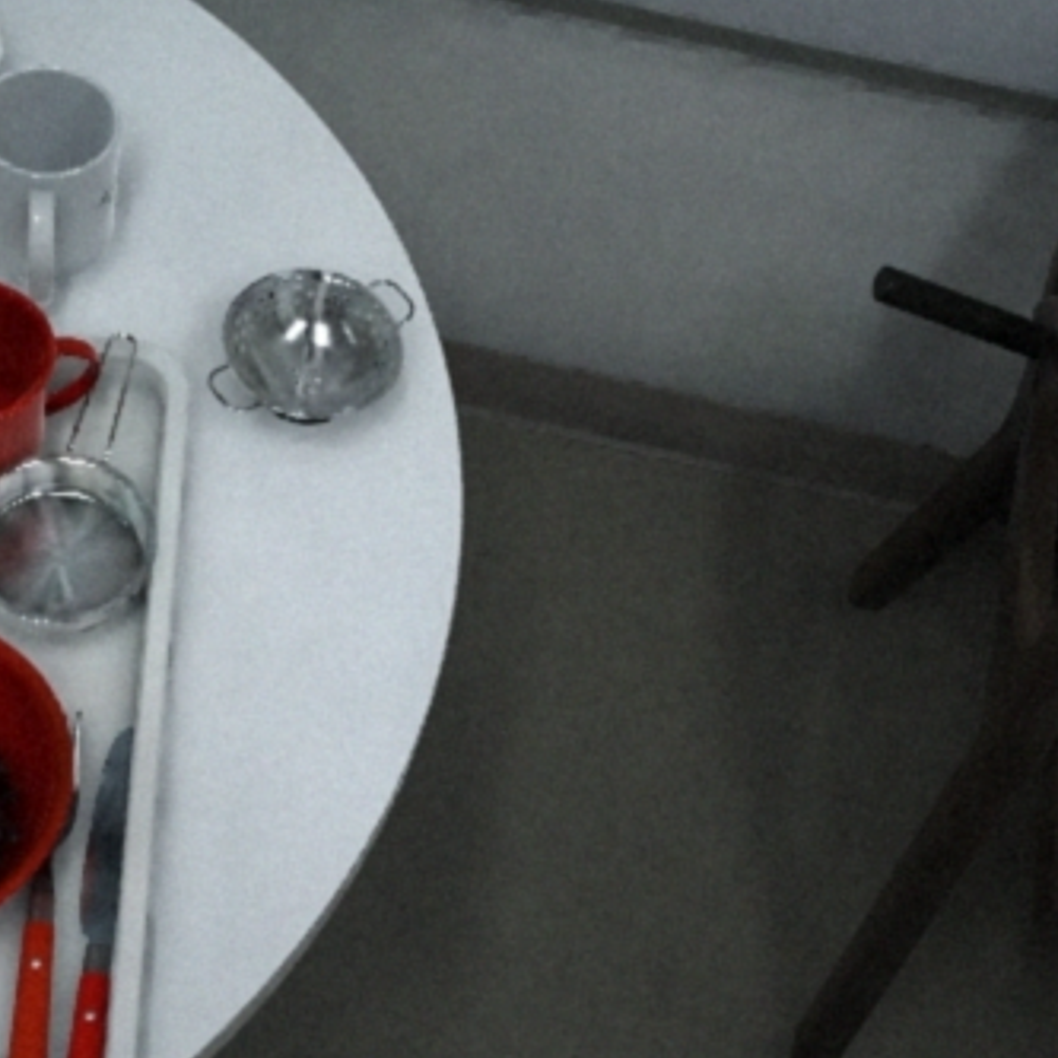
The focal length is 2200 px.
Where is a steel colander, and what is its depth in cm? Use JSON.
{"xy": [265, 338], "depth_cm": 123.5}
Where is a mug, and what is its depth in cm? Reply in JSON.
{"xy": [65, 185], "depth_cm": 118.6}
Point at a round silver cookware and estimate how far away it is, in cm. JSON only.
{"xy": [23, 535], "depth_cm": 114.6}
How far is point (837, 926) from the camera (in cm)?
186.0
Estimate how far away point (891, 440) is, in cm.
206.2
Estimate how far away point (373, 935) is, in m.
1.801
